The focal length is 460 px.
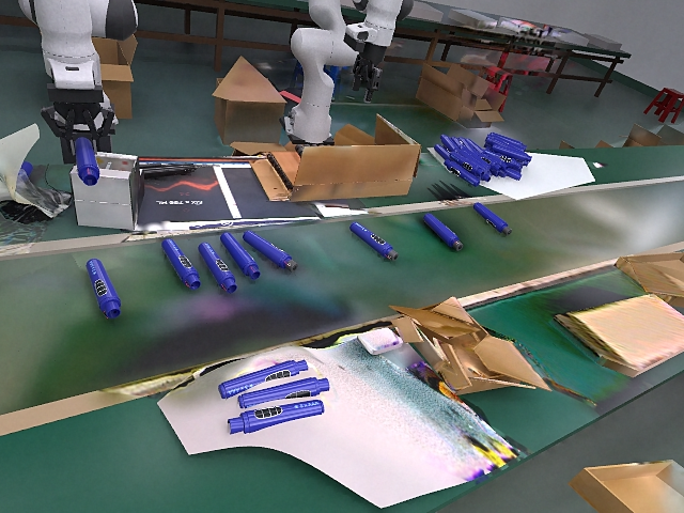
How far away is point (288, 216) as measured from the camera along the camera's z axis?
1.38 meters

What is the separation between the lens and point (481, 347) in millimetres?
1056

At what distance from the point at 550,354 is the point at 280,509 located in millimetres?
774

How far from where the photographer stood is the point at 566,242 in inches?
66.11

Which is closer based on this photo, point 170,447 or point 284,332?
point 170,447

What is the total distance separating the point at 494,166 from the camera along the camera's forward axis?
1.89m

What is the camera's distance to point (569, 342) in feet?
4.00

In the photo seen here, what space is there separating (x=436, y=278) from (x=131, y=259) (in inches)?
31.47

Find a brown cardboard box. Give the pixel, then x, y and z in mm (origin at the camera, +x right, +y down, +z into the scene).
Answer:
[437, 330], at (220, 170, 1059)

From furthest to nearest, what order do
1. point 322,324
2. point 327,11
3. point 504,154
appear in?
point 504,154, point 327,11, point 322,324

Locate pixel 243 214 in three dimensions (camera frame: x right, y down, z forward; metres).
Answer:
(-0.281, -0.121, 1.335)

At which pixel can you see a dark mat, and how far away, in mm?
(189, 206), 1307 mm

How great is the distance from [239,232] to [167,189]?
0.26 meters

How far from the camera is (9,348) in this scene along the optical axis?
0.86 m

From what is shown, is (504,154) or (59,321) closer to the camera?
(59,321)

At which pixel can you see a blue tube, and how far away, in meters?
[83, 165], 0.955 meters

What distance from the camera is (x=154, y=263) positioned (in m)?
1.12

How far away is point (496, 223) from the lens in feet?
5.28

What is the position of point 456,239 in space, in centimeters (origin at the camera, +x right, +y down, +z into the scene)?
(36.1, -5.2, 145.1)

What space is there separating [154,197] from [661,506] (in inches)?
54.21
